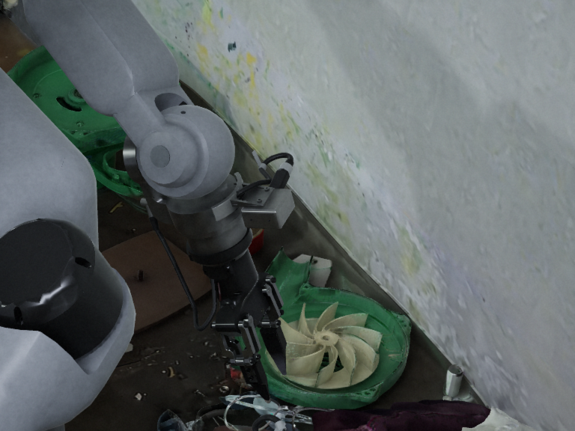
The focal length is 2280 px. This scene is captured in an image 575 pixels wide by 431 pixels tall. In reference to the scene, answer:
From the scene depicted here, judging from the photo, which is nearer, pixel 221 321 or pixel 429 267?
pixel 221 321

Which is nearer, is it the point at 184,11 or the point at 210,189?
the point at 210,189

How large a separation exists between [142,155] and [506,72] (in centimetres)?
37.3

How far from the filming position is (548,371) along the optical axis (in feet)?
7.887

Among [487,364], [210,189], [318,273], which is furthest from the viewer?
[318,273]

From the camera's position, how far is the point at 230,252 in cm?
231.3

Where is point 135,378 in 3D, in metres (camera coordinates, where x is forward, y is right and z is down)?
(2.570, -0.172, 0.184)

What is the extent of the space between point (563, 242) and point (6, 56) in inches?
40.83

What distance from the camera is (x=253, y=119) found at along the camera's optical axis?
9.156ft

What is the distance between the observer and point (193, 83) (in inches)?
114.16

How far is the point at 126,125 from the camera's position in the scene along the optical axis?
226.2cm

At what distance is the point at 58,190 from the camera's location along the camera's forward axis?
6.049ft

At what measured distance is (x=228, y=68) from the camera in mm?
2802

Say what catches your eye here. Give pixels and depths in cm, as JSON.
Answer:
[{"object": "cream fan impeller", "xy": [299, 340], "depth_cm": 255.4}, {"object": "small metal tube", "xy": [456, 377], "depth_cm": 254.0}]

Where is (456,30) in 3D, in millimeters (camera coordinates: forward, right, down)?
(2336, 173, -190)

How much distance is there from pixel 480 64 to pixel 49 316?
72.4 centimetres

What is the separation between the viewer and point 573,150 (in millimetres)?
2229

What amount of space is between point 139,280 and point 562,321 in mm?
573
